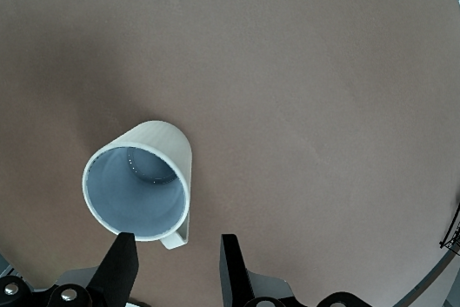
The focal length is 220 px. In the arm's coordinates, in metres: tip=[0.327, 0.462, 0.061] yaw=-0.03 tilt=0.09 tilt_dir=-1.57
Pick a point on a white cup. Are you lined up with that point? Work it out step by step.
White cup: pixel (139, 166)
Going straight down, the gripper lands at: (185, 191)
Offset right in the picture ≈ -0.057 m
Offset up in the picture ≈ -0.018 m (as if seen from straight overhead; perspective puts the point's pixel above the landing spot)
Picture right, in the arm's axes = (cos(yaw), sin(yaw)) = (cos(-0.03), sin(-0.03)) = (1.000, -0.030)
Picture up, in the arm's axes = (-sin(yaw), cos(yaw)) = (0.030, 1.000)
Move = offset right × picture right + offset up × picture up = -0.057 × (1.000, -0.030) + (-0.018) × (0.030, 1.000) = (-0.058, -0.016) m
New position = tip + move = (0.327, 0.462) + (-0.058, -0.016) = (0.269, 0.446) m
Distance to move = √((-0.058)² + (-0.016)²) = 0.060 m
Lined up (within 0.02 m)? 0.060 ≥ 0.02, so no
